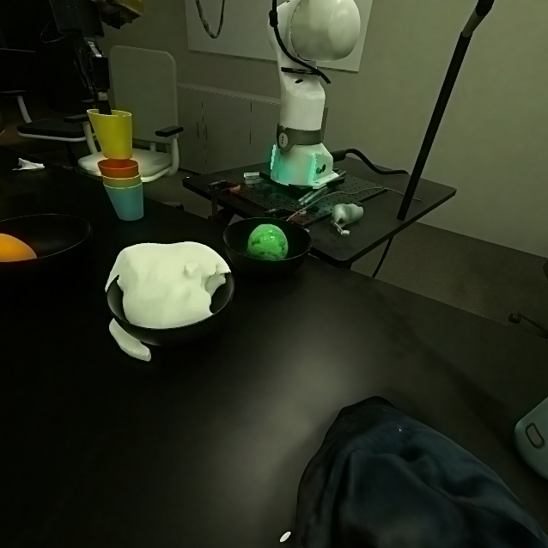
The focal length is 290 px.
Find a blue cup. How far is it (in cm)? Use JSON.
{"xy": [124, 202], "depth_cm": 65.8}
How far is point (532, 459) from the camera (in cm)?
32.1
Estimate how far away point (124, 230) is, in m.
0.657
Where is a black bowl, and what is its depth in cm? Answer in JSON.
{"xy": [55, 246], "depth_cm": 55.9}
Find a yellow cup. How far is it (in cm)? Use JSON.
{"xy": [112, 141], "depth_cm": 58.7}
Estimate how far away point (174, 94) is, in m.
1.880
